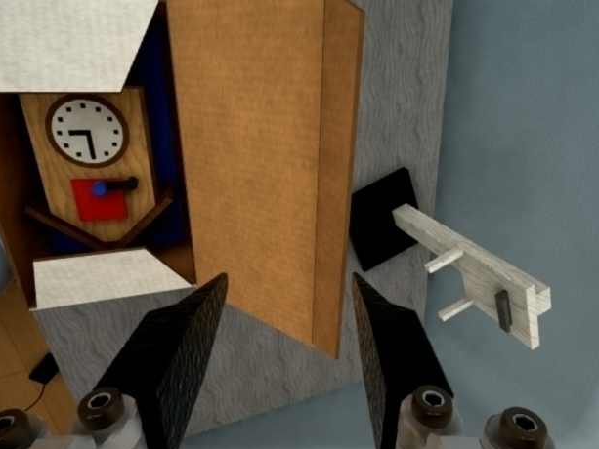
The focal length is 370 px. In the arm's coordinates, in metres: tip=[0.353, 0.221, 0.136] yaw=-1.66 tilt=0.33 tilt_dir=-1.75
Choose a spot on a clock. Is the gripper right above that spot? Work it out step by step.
Clock: at (78, 182)
Spot straight below the gripper: (238, 185)
Gap right in the image ≈ -0.101 m
Gap up in the image ≈ -0.008 m
Image right, in the arm's axes = (cos(yaw), sin(yaw)) = (cos(-1.66), sin(-1.66)) = (-0.089, -0.996)
Image up, in the arm's axes = (-sin(yaw), cos(yaw)) = (0.996, -0.089)
Move = gap right * image right + gap up * image up = -0.101 * (-0.089, -0.996) + (-0.008) * (0.996, -0.089) = (0.001, 0.101) m
Target = tip + move = (0.353, 0.221) + (0.001, 0.101) = (0.354, 0.322) m
Distance to move = sqrt(0.001^2 + 0.101^2) = 0.101 m
Lined up (within 0.02 m)? 0.101 >= 0.02, so no
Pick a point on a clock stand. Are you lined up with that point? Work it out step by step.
Clock stand: at (396, 217)
Spot straight below the gripper: (238, 185)
Gap right in the image ≈ 0.218 m
Gap up in the image ≈ -0.110 m
Image right, in the arm's axes = (cos(yaw), sin(yaw)) = (cos(-1.66), sin(-1.66)) = (-0.089, -0.996)
Image up, in the arm's axes = (-sin(yaw), cos(yaw)) = (0.996, -0.089)
Move = gap right * image right + gap up * image up = 0.218 * (-0.089, -0.996) + (-0.110) * (0.996, -0.089) = (-0.129, -0.207) m
Target = tip + move = (0.353, 0.221) + (-0.129, -0.207) = (0.224, 0.014) m
Distance to move = sqrt((-0.129)^2 + (-0.207)^2) = 0.244 m
Lined up (within 0.02 m)? 0.244 >= 0.02, so no
